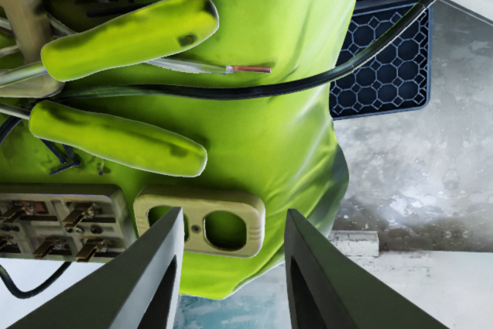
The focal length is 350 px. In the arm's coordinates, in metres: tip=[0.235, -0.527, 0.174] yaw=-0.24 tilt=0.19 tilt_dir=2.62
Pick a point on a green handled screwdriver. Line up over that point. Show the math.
Green handled screwdriver: pixel (132, 36)
Going straight down, the gripper lands at: (268, 109)
Error right in the picture ≈ -0.063 m
Error up in the picture ≈ 0.042 m
Picture right, in the arm's axes = (cos(yaw), sin(yaw)) = (cos(-0.24), sin(-0.24)) = (0.971, -0.238)
Picture up, in the arm's axes = (-sin(yaw), cos(yaw)) = (0.238, 0.971)
Move = error right × picture right + error up × picture up = -0.063 × (0.971, -0.238) + 0.042 × (0.238, 0.971) = (-0.051, 0.056) m
Target = tip + move = (0.235, -0.527) + (-0.051, 0.056) = (0.184, -0.471) m
Distance to move = √((-0.051)² + 0.056²) = 0.076 m
Lined up before the move (within 0.02 m)? 0.076 ≥ 0.02, so no
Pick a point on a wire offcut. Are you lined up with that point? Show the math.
Wire offcut: pixel (220, 71)
Going straight down, the gripper lands at: (268, 109)
Error right in the picture ≈ -0.025 m
Error up in the picture ≈ 0.024 m
Picture right, in the arm's axes = (cos(yaw), sin(yaw)) = (cos(-0.24), sin(-0.24)) = (0.971, -0.238)
Picture up, in the arm's axes = (-sin(yaw), cos(yaw)) = (0.238, 0.971)
Move = error right × picture right + error up × picture up = -0.025 × (0.971, -0.238) + 0.024 × (0.238, 0.971) = (-0.019, 0.029) m
Target = tip + move = (0.235, -0.527) + (-0.019, 0.029) = (0.216, -0.498) m
Distance to move = √((-0.019)² + 0.029²) = 0.035 m
Lined up (within 0.02 m)? 0.035 ≥ 0.02, so no
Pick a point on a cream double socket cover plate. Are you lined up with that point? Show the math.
Cream double socket cover plate: pixel (204, 205)
Going straight down, the gripper lands at: (268, 109)
Error right in the picture ≈ -0.034 m
Error up in the picture ≈ -0.059 m
Picture right, in the arm's axes = (cos(yaw), sin(yaw)) = (cos(-0.24), sin(-0.24)) = (0.971, -0.238)
Picture up, in the arm's axes = (-sin(yaw), cos(yaw)) = (0.238, 0.971)
Move = error right × picture right + error up × picture up = -0.034 × (0.971, -0.238) + (-0.059) × (0.238, 0.971) = (-0.047, -0.049) m
Target = tip + move = (0.235, -0.527) + (-0.047, -0.049) = (0.188, -0.576) m
Distance to move = √((-0.047)² + (-0.049)²) = 0.068 m
Lined up (within 0.02 m)? 0.068 ≥ 0.02, so no
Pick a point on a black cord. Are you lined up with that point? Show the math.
Black cord: pixel (80, 92)
Going straight down, the gripper lands at: (268, 109)
Error right in the picture ≈ -0.108 m
Error up in the picture ≈ 0.004 m
Picture right, in the arm's axes = (cos(yaw), sin(yaw)) = (cos(-0.24), sin(-0.24)) = (0.971, -0.238)
Picture up, in the arm's axes = (-sin(yaw), cos(yaw)) = (0.238, 0.971)
Move = error right × picture right + error up × picture up = -0.108 × (0.971, -0.238) + 0.004 × (0.238, 0.971) = (-0.104, 0.030) m
Target = tip + move = (0.235, -0.527) + (-0.104, 0.030) = (0.131, -0.497) m
Distance to move = √((-0.104)² + 0.030²) = 0.108 m
Lined up (within 0.02 m)? 0.108 ≥ 0.02, so no
